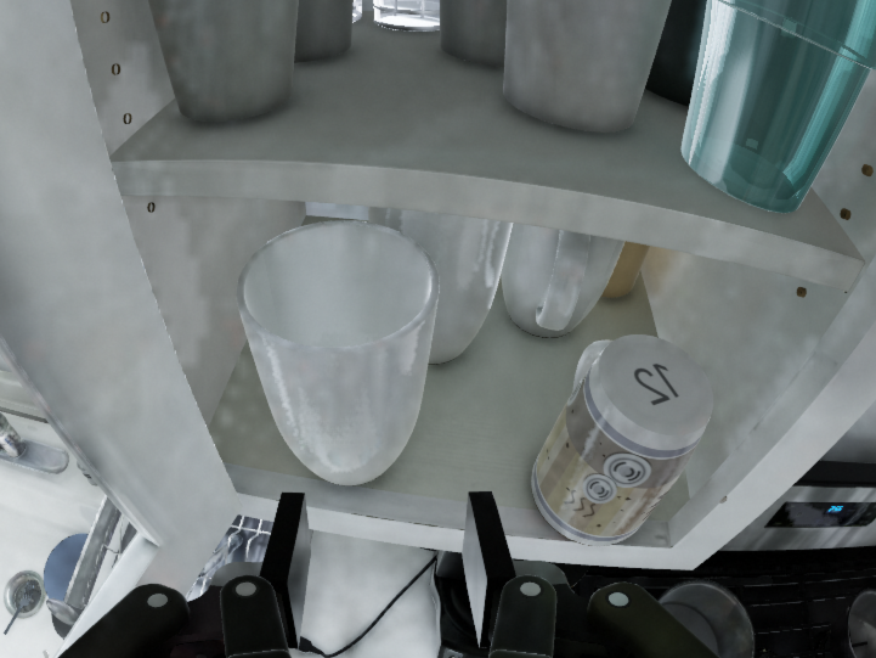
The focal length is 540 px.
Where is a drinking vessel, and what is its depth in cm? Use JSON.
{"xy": [354, 367], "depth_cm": 22.7}
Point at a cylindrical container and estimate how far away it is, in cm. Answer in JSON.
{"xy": [656, 391], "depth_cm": 25.0}
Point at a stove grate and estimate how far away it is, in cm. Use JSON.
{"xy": [803, 600], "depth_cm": 68.9}
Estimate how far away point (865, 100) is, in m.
0.16
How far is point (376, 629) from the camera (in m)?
0.74
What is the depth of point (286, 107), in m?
0.23
